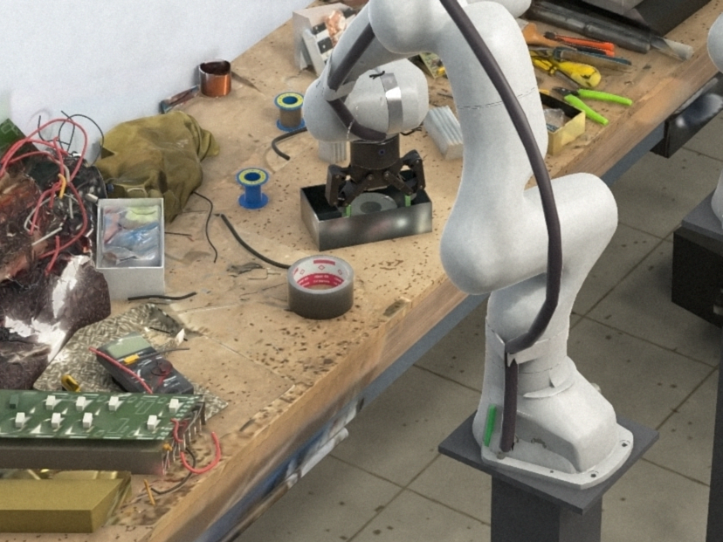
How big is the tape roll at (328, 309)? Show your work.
Real span ≈ 9.7 cm
Edge pixels: (287, 287), (353, 287)
Span in pixels = 353 - 287 = 66 px
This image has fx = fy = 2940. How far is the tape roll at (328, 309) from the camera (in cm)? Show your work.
Depth = focal length · real span / span in pixels = 2940 · 9.7 / 66 = 432.1 cm
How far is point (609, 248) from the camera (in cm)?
579.0
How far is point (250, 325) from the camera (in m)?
4.320
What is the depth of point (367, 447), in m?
5.322
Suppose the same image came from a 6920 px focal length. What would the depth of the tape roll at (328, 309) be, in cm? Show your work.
Depth = focal length · real span / span in pixels = 6920 · 9.7 / 66 = 1017.0 cm
